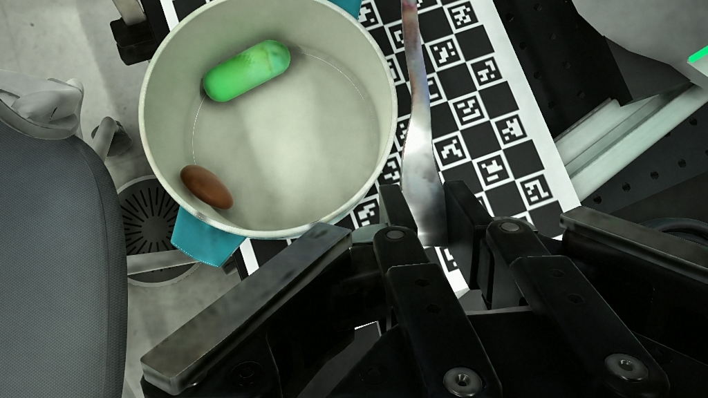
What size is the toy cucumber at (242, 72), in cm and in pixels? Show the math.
True span ≈ 5.3 cm
Endpoints: (205, 91), (288, 49)
Apparent span = √((288 - 205)² + (91 - 49)²) = 93 px
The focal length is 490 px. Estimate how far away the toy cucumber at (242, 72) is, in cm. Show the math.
Distance from the camera = focal length × true span / apparent span = 490 × 5.3 / 93 = 27.9 cm
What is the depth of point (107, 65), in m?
1.141
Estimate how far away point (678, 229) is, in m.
0.353
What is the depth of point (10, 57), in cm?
112.3
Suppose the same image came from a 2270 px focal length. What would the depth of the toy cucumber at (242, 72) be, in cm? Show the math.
Distance from the camera = focal length × true span / apparent span = 2270 × 5.3 / 93 = 129.4 cm
